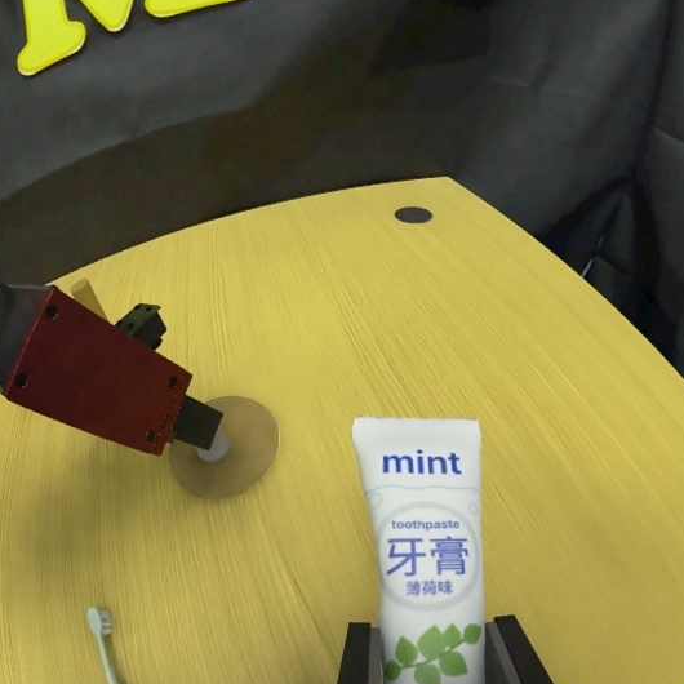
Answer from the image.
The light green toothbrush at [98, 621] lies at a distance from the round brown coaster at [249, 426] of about 8.0in.
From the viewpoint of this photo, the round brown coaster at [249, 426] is 12.3in away.
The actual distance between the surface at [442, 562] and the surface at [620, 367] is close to 13.8in.
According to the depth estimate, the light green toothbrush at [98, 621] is 7.3in from the camera.
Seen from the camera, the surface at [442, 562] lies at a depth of 3.9in.
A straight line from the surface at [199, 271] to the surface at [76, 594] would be 16.1in long.
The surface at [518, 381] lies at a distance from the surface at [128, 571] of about 14.6in.
